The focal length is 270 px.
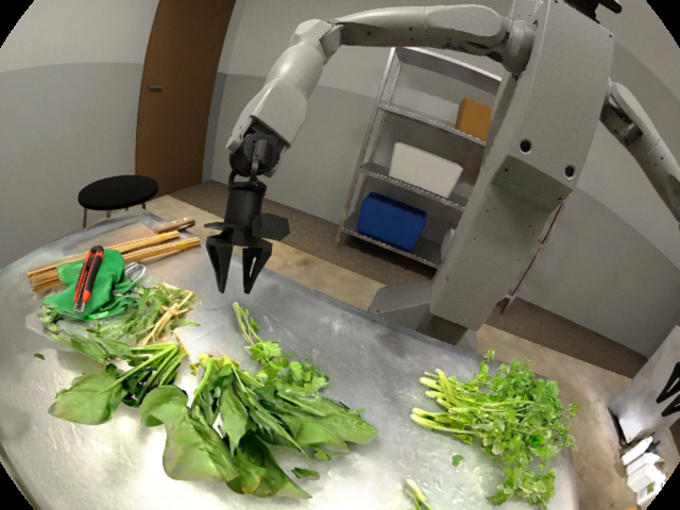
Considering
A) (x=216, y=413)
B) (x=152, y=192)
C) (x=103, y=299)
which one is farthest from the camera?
(x=152, y=192)

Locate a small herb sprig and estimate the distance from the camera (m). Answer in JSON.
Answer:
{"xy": [296, 376], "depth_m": 0.344}

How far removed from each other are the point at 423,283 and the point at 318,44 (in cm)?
93.8

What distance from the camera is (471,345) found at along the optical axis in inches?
36.82

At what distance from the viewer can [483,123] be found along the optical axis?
1.477m

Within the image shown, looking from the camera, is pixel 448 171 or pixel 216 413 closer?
pixel 216 413

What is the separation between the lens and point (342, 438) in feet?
0.908

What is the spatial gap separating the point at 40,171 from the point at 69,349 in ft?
5.852

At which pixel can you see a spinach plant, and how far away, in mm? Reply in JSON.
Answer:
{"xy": [103, 388], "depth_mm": 186}

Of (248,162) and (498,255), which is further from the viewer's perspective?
(498,255)

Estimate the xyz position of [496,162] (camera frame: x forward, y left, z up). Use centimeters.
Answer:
(52.6, -35.4, 21.0)

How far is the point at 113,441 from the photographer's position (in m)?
0.189

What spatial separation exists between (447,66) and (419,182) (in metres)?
0.869

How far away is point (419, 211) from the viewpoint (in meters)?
2.119

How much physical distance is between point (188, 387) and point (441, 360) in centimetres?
42.7

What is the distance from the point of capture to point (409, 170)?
1.773 meters

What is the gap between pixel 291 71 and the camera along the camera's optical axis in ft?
1.428

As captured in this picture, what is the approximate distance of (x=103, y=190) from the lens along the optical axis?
1041mm

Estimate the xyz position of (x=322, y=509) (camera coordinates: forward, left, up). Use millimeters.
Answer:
(211, 19, -282)

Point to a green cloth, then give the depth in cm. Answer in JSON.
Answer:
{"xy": [116, 286], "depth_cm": 37.3}
